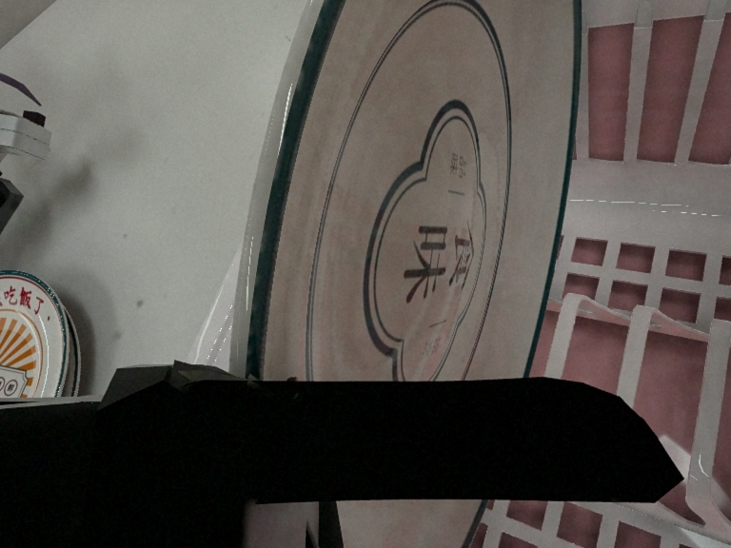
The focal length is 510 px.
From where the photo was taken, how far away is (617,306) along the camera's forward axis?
24.1cm

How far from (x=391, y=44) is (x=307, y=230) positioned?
0.04 metres

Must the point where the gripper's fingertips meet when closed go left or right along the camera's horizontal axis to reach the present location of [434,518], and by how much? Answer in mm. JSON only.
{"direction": "right", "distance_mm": 32}

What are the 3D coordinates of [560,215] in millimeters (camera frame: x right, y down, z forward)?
(75, -23, 196)

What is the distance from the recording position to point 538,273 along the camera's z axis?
19.9 cm

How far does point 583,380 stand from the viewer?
233 millimetres

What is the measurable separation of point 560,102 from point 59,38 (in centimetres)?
65.5

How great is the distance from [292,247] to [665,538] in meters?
0.20

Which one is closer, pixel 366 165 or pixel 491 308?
pixel 366 165

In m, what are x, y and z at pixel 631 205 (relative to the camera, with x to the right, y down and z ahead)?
(0.127, -0.032, 0.244)

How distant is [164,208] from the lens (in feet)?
1.33

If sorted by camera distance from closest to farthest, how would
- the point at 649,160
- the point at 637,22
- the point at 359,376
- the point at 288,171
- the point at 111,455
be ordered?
the point at 111,455
the point at 288,171
the point at 359,376
the point at 637,22
the point at 649,160

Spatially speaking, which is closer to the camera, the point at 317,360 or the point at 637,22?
the point at 317,360

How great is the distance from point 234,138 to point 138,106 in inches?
5.57

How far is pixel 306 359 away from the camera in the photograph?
0.08 metres

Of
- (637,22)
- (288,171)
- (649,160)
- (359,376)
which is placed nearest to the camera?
(288,171)

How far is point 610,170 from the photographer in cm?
23.9

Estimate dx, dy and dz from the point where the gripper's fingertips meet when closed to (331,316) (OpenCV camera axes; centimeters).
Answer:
(0.6, -0.6, 1.4)

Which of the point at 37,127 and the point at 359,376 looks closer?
the point at 359,376

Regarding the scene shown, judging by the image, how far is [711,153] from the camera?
21.4 centimetres

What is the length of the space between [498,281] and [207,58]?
15.79 inches

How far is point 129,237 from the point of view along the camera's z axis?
406 millimetres

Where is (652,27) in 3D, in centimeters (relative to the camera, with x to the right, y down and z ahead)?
(9.7, -8.4, 17.3)

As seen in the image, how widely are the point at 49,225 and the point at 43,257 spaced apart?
0.03m

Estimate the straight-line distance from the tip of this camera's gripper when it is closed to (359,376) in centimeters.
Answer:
3.1

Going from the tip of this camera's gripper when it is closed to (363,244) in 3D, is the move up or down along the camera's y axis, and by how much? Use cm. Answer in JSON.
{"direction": "up", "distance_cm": 1.9}

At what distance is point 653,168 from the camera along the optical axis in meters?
0.23
